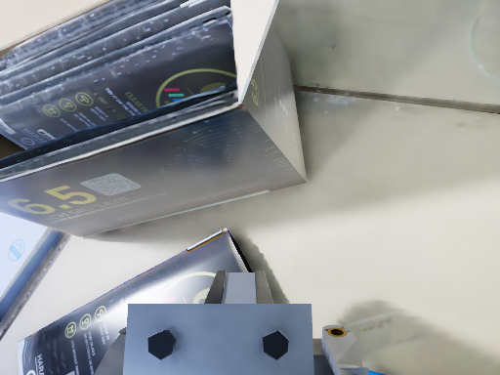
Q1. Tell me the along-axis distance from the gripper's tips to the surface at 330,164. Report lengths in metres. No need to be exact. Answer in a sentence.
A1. The gripper's remaining advance to be level with the surface at 330,164 is 0.06 m.

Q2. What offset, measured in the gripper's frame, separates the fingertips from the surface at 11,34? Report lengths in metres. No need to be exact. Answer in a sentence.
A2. Getting the fingertips onto the surface at 11,34 requires moving 0.14 m to the left, 0.13 m up and 0.08 m forward.

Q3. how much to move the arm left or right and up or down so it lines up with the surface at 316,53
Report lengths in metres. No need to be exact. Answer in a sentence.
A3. To face the surface at 316,53 head-on, the hand should translate 0.05 m to the right and 0.12 m up.

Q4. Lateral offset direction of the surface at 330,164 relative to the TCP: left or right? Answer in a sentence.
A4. From the hand's current position, the surface at 330,164 is to the right.

